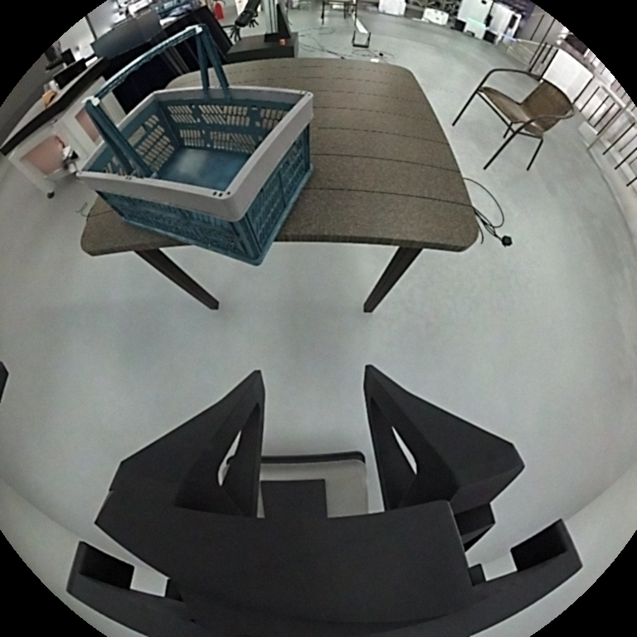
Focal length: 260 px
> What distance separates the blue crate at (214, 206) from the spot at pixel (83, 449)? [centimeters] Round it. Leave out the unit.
149
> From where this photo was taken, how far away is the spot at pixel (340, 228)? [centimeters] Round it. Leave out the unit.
36
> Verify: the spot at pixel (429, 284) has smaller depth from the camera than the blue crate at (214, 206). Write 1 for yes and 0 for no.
0
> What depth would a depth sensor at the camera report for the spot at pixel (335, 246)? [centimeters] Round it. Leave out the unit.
109
